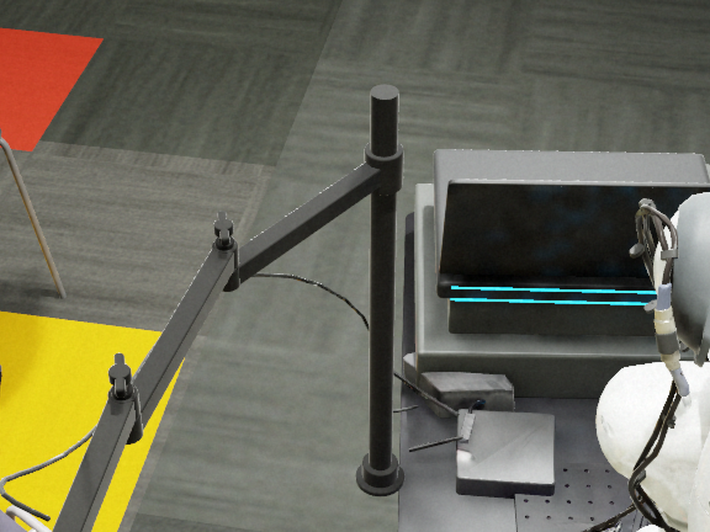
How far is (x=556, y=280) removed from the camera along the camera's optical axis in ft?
5.92

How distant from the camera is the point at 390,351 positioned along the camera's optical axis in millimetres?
1626

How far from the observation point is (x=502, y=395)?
1839mm

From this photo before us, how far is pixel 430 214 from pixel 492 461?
0.43 metres

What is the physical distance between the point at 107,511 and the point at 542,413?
1.27 metres

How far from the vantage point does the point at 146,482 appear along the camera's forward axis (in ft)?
9.59

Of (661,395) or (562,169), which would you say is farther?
(562,169)

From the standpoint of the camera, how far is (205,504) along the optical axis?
287.7 cm

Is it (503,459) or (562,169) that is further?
(562,169)

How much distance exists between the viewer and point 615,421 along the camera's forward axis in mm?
1274

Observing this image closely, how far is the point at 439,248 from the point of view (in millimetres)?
1855

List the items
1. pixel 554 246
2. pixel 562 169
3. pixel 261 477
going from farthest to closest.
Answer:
1. pixel 261 477
2. pixel 562 169
3. pixel 554 246

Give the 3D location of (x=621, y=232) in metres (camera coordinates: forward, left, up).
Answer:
(1.699, -0.311, 0.040)

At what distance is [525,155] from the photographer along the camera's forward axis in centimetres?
201.1

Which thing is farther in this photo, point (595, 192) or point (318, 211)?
point (595, 192)

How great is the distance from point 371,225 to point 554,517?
445 millimetres

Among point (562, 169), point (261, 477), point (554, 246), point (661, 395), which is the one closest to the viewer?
point (661, 395)

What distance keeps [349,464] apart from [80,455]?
0.55m

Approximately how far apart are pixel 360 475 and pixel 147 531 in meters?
1.16

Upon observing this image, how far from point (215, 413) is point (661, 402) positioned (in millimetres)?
1908

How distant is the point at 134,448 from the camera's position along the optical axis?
299.3 centimetres

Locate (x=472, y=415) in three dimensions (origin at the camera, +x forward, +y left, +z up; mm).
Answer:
(1800, -146, -185)

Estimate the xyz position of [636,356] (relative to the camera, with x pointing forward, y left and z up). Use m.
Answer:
(1.830, -0.353, -0.114)
